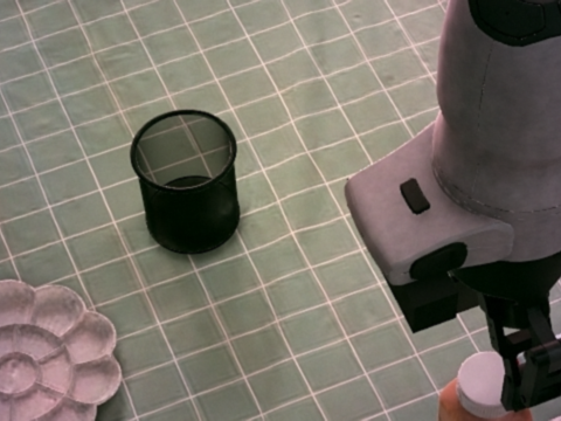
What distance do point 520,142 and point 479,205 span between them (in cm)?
6.1

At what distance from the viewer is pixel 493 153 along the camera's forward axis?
79.0cm

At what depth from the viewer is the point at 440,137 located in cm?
83.5

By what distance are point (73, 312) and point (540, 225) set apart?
2.173ft

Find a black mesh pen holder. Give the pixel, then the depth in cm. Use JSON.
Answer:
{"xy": [180, 171], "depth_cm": 148.3}

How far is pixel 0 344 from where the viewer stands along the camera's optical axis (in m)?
1.398

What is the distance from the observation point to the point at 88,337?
4.589 ft

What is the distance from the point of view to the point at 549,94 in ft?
2.458

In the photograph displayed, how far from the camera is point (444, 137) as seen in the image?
32.62 inches

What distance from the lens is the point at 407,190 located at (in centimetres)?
85.1

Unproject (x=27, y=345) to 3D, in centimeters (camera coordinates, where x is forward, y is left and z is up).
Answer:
(139.6, 21.4, -11.4)

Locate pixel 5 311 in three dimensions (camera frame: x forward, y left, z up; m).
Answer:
(1.417, 0.236, -0.087)

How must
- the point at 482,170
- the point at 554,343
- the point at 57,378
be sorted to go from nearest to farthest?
1. the point at 482,170
2. the point at 554,343
3. the point at 57,378

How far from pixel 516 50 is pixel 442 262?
5.92 inches

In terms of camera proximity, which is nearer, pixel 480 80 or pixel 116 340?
pixel 480 80

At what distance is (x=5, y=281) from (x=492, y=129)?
0.734m

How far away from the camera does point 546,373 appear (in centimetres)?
91.2

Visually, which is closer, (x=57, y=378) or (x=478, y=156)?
(x=478, y=156)
